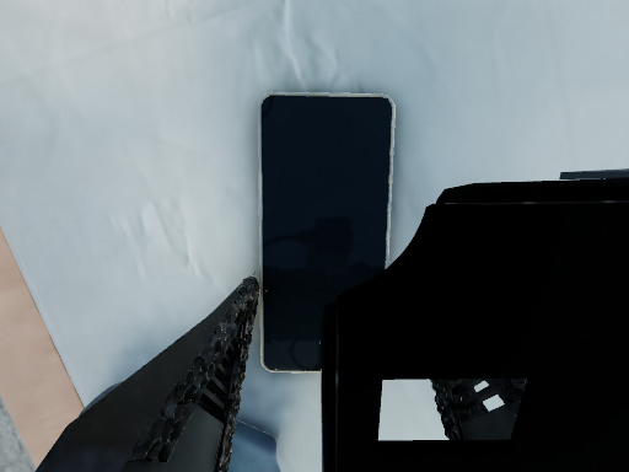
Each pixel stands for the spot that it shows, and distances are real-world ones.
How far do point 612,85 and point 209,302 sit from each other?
29.0 cm

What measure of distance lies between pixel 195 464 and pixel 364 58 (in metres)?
0.20

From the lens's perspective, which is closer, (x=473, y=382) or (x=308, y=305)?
(x=473, y=382)

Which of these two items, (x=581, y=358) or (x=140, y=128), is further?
(x=140, y=128)

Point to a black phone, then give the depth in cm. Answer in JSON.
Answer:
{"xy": [353, 138], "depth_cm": 11.3}

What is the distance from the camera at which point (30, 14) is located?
0.12m

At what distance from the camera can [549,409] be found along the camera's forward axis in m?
0.02

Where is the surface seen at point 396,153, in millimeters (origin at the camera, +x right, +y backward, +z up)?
(52, -125, 53)

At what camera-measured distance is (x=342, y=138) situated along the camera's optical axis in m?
0.11

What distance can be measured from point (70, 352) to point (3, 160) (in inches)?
5.19

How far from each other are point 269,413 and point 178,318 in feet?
0.30

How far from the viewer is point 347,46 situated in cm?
11.9

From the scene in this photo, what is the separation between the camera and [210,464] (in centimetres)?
7.2

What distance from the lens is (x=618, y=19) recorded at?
0.12 meters

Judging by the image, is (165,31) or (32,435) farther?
(32,435)

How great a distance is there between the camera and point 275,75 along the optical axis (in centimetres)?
12.1

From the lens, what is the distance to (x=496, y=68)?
0.12 metres

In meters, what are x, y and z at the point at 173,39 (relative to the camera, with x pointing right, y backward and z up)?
(-0.085, -0.119, 0.119)
